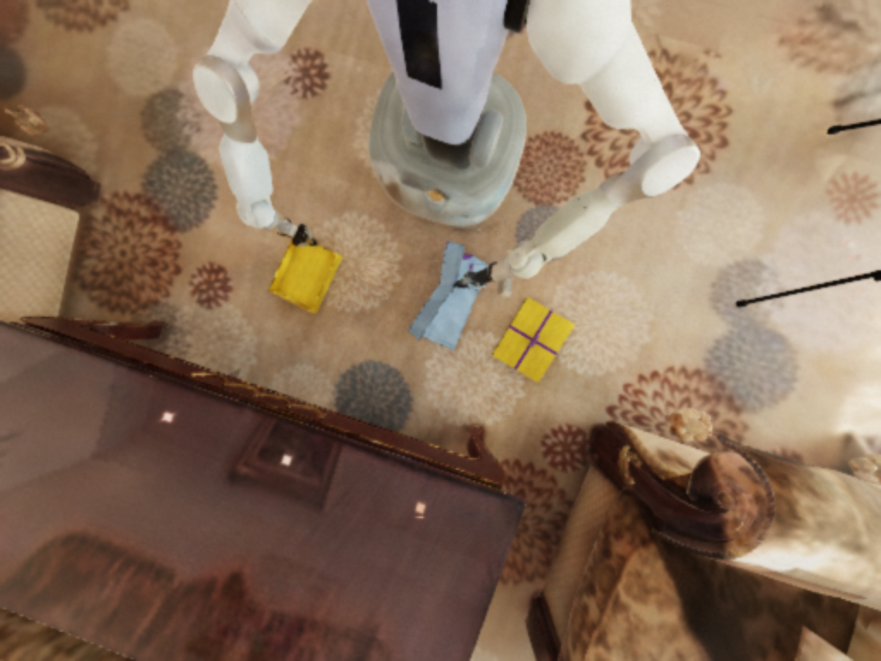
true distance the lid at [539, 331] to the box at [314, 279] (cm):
104.4
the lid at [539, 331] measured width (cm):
24.3
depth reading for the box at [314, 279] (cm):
119.7
